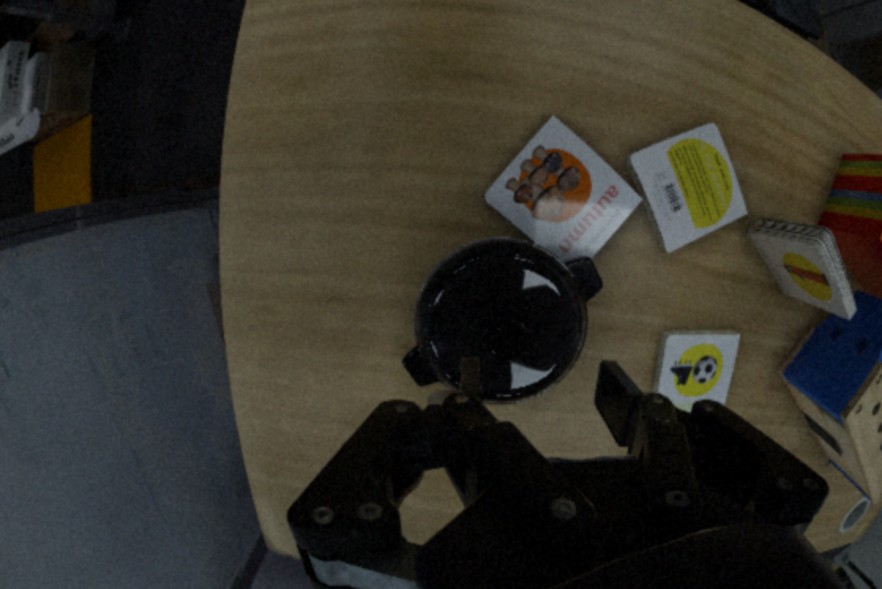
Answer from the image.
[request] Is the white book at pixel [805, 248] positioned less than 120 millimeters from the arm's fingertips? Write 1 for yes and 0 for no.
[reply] 0
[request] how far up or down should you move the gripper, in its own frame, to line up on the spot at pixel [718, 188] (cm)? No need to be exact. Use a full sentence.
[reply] In gripper coordinates, the vertical correction needed to align with the spot at pixel [718, 188] is 11 centimeters up.
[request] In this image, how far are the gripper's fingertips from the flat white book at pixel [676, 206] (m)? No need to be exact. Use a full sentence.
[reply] From the fingertips, the distance to the flat white book at pixel [676, 206] comes to 0.23 meters.
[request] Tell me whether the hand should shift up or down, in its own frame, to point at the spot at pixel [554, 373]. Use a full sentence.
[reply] In the gripper's frame, pointing straight at the spot at pixel [554, 373] requires the gripper to move down.
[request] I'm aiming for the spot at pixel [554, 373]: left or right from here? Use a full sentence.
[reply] From the hand's current position, the spot at pixel [554, 373] is to the right.
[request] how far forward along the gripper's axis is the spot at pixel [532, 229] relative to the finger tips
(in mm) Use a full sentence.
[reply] Counting only the direction the gripper points, the spot at pixel [532, 229] is ahead of the jaw tips by 158 millimeters.
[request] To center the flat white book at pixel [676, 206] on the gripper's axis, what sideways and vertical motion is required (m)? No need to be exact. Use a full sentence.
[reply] The in-plane displacement from the gripper axis to the flat white book at pixel [676, 206] amounts to 0.15 meters right and 0.09 meters up.
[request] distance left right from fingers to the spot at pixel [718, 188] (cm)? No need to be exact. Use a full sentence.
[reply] In the left-right direction, the spot at pixel [718, 188] is displaced from the claw by 19 centimeters right.
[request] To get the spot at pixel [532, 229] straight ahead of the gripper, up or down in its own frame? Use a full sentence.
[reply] To aim directly at the spot at pixel [532, 229], the end effector must shift, in its own frame, up.
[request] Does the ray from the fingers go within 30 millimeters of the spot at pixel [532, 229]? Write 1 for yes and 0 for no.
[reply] 0
